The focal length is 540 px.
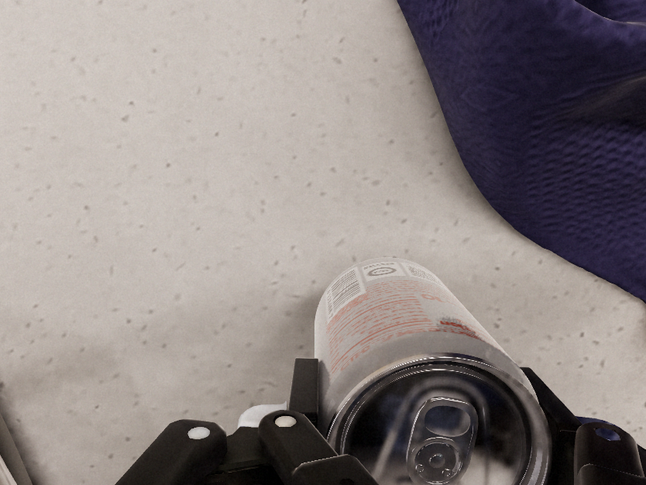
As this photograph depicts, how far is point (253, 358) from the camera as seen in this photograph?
0.259m

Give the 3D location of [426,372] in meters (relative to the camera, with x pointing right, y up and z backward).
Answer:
(0.024, -0.030, -0.123)

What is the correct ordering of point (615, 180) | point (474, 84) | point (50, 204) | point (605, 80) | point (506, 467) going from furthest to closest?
point (50, 204), point (615, 180), point (474, 84), point (605, 80), point (506, 467)

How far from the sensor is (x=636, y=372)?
26.2cm

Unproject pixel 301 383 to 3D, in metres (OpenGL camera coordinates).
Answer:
(-0.006, -0.038, -0.141)

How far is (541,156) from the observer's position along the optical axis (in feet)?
0.665

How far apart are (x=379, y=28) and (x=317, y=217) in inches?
3.32

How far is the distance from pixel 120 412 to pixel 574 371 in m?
0.226

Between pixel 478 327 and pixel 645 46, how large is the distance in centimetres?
9.0

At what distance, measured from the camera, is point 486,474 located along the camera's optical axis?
127 millimetres

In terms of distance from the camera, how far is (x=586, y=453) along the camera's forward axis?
0.109 m

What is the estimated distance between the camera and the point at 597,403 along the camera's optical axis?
0.265 metres

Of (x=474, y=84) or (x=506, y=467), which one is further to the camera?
(x=474, y=84)

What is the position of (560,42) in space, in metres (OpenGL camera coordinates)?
(0.068, 0.057, -0.159)

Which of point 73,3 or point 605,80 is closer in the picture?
point 605,80

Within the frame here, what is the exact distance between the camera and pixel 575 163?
0.211 metres

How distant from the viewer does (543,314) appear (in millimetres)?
257

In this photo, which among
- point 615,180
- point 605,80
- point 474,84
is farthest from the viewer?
point 615,180

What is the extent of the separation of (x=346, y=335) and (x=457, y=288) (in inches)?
4.71

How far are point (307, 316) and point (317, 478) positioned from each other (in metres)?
0.166

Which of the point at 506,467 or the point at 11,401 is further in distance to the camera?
the point at 11,401

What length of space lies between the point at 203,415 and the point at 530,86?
0.673 ft

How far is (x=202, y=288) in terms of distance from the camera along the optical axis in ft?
0.829
